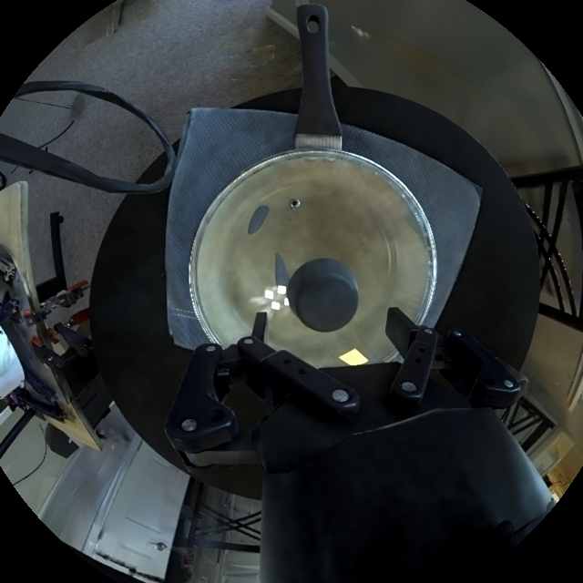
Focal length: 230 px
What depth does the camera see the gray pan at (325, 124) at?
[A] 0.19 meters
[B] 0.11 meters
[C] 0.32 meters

A

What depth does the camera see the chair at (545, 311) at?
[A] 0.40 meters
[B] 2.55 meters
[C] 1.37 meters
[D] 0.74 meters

A

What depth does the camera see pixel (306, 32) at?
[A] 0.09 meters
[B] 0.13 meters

B

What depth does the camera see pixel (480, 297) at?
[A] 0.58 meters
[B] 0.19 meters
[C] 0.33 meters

C

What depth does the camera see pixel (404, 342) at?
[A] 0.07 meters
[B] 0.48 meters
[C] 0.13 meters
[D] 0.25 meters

C

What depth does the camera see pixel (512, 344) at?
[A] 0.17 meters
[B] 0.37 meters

B

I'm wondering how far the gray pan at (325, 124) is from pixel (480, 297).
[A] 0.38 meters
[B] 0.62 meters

A

